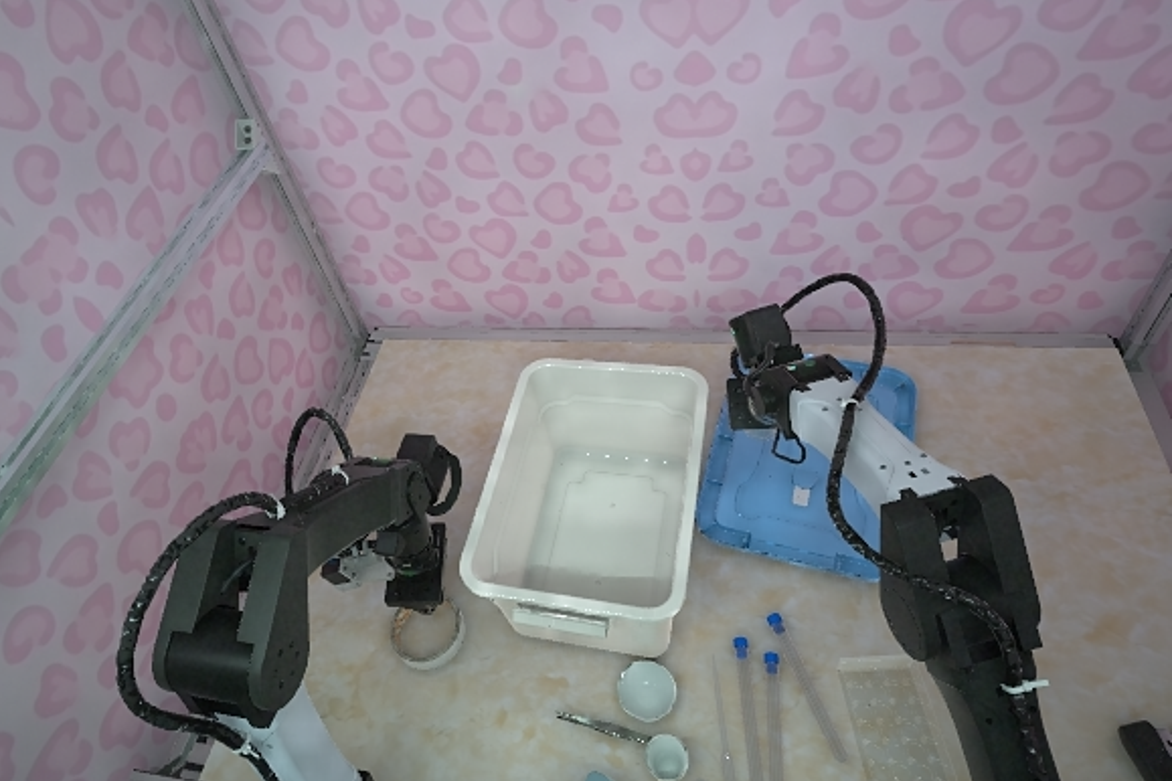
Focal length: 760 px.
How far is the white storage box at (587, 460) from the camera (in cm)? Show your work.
Real span ≈ 33.8 cm
Edge pixels: (564, 641), (601, 360)
Span in the image = √((601 − 564)² + (641 − 360)²) = 283 px
Depth = focal length × real span ÷ span in the image = 760 × 33.8 ÷ 283 = 90.8 cm
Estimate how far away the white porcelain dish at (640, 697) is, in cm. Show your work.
Real span ≈ 6.5 cm
Edge pixels: (625, 711), (667, 670)
Span in the image = √((667 − 625)² + (711 − 670)²) = 59 px
Depth = focal length × real span ÷ span in the image = 760 × 6.5 ÷ 59 = 83.7 cm
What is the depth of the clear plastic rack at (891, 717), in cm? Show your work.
Real span ≈ 8.1 cm
Edge pixels: (856, 741), (937, 719)
Span in the image = √((937 − 856)² + (741 − 719)²) = 84 px
Depth = focal length × real span ÷ span in the image = 760 × 8.1 ÷ 84 = 73.3 cm
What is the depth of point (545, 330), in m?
1.28
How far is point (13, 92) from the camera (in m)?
0.73
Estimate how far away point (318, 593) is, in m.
1.01
